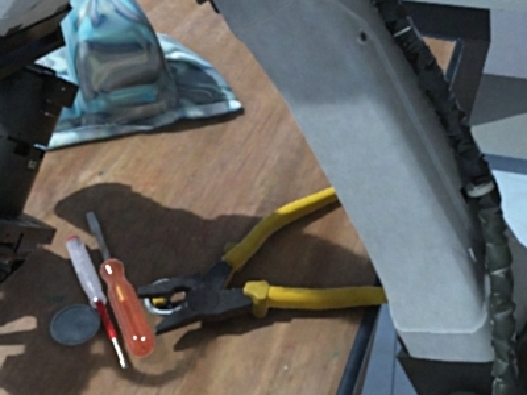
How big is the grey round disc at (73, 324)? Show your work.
True size ≈ 3.8 cm
Endpoints: (50, 324), (99, 324)
Size in pixels = 99 - 50 = 49 px
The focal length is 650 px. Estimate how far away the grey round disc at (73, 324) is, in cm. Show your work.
Depth = focal length · true size / size in pixels = 650 · 3.8 / 49 = 50.4 cm
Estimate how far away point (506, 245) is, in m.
0.272
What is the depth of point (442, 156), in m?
0.276
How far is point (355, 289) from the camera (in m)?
0.512
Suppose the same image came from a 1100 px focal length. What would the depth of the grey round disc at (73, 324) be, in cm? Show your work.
Depth = focal length · true size / size in pixels = 1100 · 3.8 / 49 = 85.3 cm
